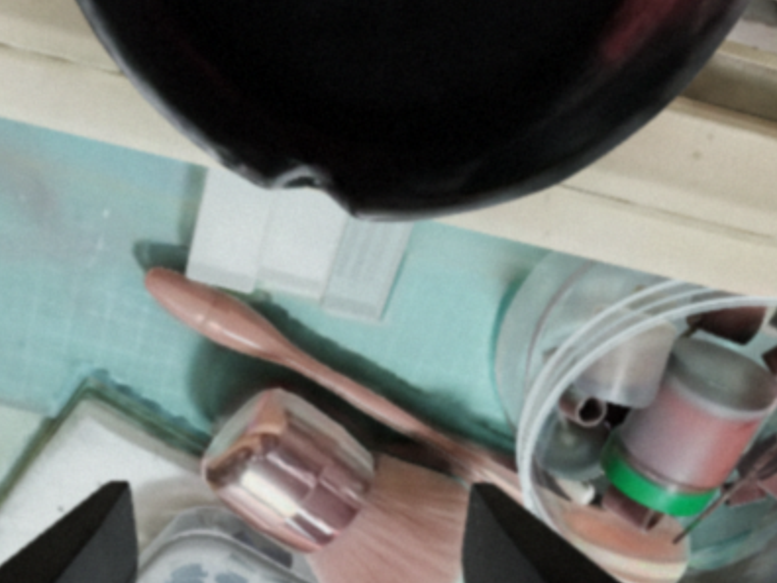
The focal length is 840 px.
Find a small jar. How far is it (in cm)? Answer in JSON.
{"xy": [719, 428], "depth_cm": 19.9}
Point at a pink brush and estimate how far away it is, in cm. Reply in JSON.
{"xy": [409, 554], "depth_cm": 22.9}
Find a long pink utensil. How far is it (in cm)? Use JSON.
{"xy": [256, 340], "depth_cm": 22.7}
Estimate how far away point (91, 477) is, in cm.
25.5
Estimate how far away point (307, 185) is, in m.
0.11
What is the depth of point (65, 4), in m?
0.13
